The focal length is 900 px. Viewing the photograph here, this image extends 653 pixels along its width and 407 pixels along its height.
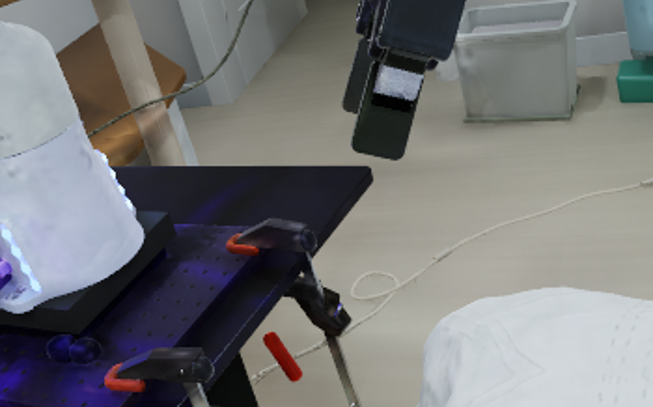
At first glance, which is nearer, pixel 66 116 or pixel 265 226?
pixel 66 116

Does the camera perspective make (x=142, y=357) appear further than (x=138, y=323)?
No

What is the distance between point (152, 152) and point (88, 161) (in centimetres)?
134.8

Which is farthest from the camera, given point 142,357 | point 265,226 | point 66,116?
point 265,226

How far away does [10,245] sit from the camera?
823mm

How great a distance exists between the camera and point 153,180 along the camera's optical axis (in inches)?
46.25

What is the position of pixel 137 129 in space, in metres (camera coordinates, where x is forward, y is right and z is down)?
(2.252, -0.478, -0.186)

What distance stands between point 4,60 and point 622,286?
1.543 m

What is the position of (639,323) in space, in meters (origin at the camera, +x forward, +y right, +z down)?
(0.797, 0.271, 0.105)

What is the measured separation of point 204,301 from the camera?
859 millimetres

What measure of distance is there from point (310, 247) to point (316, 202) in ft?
0.471

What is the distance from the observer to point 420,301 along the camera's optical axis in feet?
6.856

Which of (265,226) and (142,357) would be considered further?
(265,226)

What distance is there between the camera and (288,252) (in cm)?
92.4

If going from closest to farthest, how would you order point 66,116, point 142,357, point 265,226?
point 142,357, point 66,116, point 265,226

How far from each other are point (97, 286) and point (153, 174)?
0.365 metres

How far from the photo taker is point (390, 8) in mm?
330

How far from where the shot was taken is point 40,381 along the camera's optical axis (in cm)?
80.7

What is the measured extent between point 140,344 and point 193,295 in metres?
0.078

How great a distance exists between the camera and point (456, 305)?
204.6 cm

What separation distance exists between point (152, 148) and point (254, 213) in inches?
47.40

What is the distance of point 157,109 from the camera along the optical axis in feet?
6.972

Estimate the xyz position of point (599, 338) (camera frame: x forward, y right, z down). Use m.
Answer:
(0.787, 0.235, 0.117)
